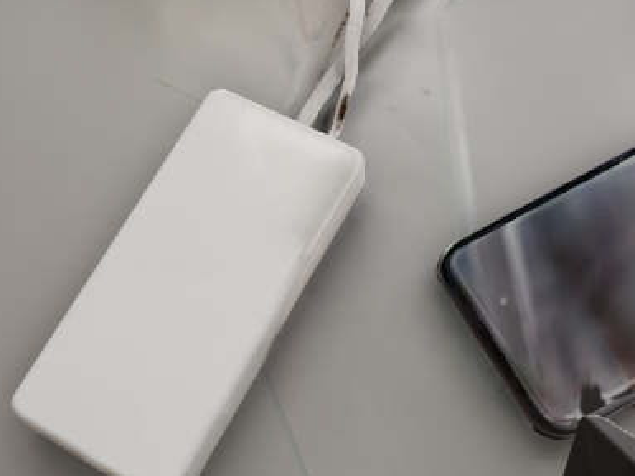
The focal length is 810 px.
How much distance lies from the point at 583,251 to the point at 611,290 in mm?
17

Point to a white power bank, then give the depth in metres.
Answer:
(241, 241), 0.289 metres

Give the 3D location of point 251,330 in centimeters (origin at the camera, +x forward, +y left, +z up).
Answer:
(27.7, 2.3, -3.2)

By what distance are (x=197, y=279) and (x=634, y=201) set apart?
0.523 ft

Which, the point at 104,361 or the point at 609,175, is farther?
the point at 609,175

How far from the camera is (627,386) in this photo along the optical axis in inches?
10.91

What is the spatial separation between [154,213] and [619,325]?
168mm

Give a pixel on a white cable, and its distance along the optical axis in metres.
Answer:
(383,0), 0.340 metres

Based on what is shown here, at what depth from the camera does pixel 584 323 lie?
0.937 ft

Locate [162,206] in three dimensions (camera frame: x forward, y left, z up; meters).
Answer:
(0.296, 0.057, 0.011)

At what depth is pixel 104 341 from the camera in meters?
0.279

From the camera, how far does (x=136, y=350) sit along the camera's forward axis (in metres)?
0.277

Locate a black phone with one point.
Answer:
(586, 325)

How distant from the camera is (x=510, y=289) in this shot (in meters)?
0.291

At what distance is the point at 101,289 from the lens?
28.6 cm

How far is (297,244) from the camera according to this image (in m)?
0.287

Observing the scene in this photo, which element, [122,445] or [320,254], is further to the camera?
[320,254]

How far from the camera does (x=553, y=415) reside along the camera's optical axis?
27.5cm

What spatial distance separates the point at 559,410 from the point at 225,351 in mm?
114

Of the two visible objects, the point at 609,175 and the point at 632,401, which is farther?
the point at 609,175
